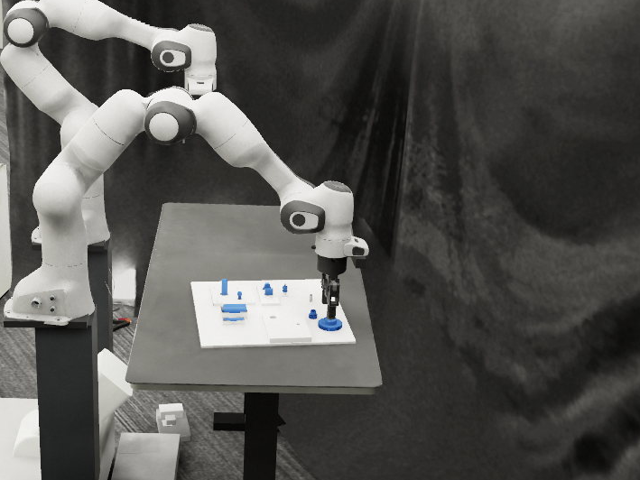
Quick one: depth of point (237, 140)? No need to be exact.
Approximately 2.8m.
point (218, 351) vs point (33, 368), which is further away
Point (33, 368), it's more distant.
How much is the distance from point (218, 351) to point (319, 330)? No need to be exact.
Around 0.3m.
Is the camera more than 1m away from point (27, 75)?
yes
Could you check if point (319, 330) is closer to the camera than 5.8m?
yes
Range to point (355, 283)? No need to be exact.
3.3m from the camera.
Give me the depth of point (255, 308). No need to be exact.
Roughly 3.1m.
